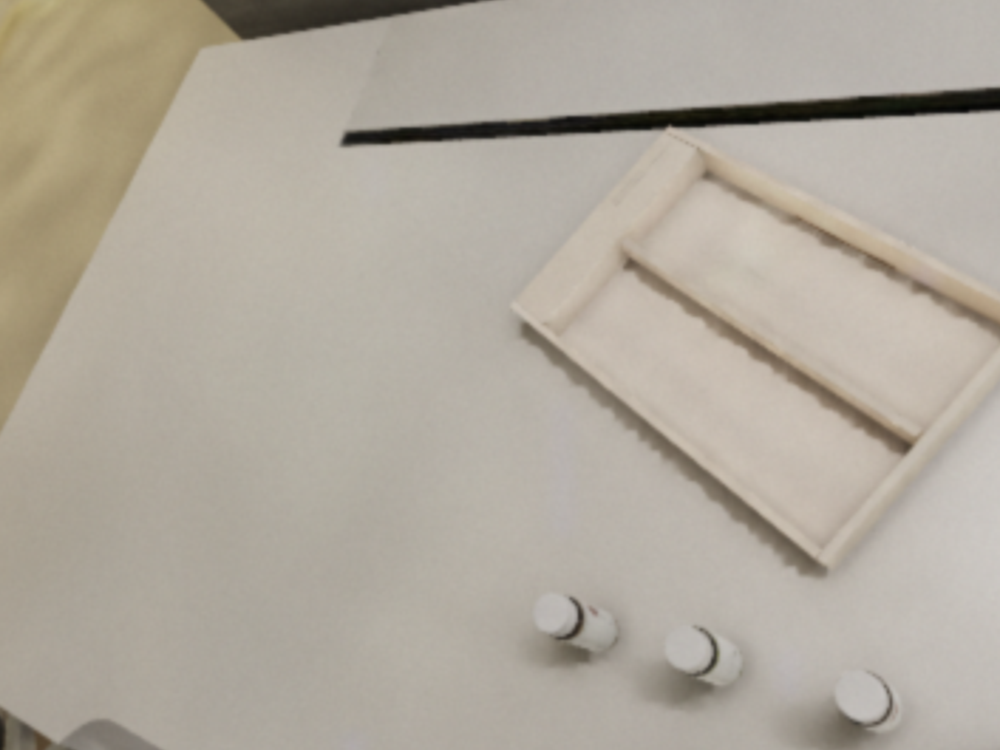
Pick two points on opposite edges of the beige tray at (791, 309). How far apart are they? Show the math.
Physical size ≈ 18.2 cm
Edges: (674, 441), (858, 219)
Apparent size = √((858 − 674)² + (441 − 219)²) = 288 px
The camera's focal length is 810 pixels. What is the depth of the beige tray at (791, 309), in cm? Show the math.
Distance from the camera = focal length × physical size ÷ apparent size = 810 × 18.2 ÷ 288 = 51.2 cm
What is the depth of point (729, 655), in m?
0.433
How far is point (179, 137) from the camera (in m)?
1.009
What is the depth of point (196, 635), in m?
0.655
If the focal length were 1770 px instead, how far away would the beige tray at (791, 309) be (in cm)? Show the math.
Distance from the camera = focal length × physical size ÷ apparent size = 1770 × 18.2 ÷ 288 = 111.9 cm
